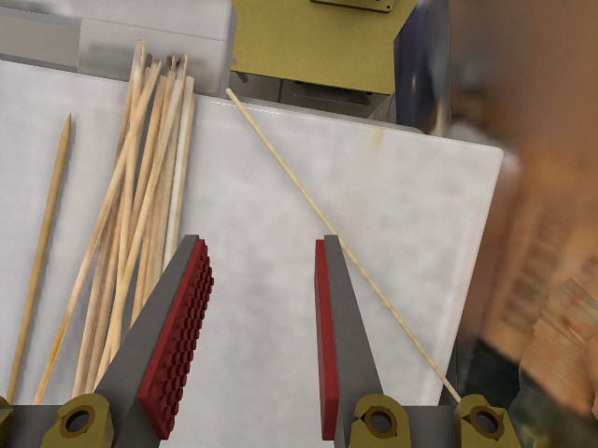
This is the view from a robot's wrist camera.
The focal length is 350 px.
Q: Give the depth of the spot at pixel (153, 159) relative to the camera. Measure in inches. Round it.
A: Around 7 inches.
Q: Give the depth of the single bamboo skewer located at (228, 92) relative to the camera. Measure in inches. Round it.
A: Around 7 inches.
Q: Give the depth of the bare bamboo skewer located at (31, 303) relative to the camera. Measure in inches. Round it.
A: Around 8 inches.
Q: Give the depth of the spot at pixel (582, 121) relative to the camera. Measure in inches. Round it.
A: Around 8 inches.
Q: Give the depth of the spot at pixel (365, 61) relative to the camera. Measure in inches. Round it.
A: Around 30 inches.
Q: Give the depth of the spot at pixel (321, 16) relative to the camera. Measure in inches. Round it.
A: Around 29 inches.
